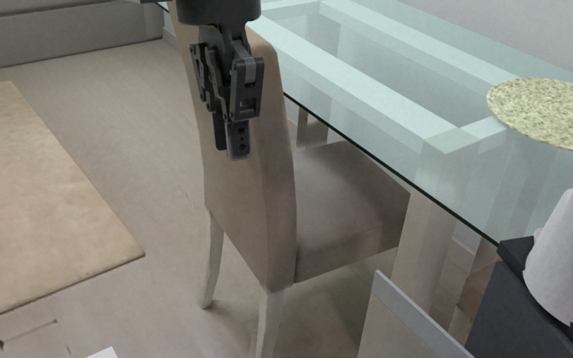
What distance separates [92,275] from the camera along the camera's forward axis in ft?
5.810

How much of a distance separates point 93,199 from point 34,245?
0.950ft

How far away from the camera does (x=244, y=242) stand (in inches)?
51.67

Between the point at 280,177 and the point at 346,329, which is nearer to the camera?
the point at 280,177

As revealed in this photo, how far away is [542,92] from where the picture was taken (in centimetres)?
128.9

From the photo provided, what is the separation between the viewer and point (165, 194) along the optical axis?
215.5 cm

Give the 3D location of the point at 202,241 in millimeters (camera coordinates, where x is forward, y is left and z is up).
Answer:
(1945, 294, -220)

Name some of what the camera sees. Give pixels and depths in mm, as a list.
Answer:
- speckled place mat (524,105): 1228 mm

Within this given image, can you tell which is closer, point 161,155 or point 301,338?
point 301,338

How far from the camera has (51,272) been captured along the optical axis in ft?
5.804

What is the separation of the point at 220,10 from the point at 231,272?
145.0 centimetres

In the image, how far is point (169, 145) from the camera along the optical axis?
2.445 m

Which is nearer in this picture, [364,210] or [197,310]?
[364,210]

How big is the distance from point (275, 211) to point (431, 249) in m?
0.374

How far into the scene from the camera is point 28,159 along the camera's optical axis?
227.4 centimetres

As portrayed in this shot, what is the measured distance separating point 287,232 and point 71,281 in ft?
2.975

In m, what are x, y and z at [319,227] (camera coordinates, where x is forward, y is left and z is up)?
(1.300, -0.076, -0.113)

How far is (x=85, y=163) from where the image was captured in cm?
229.2
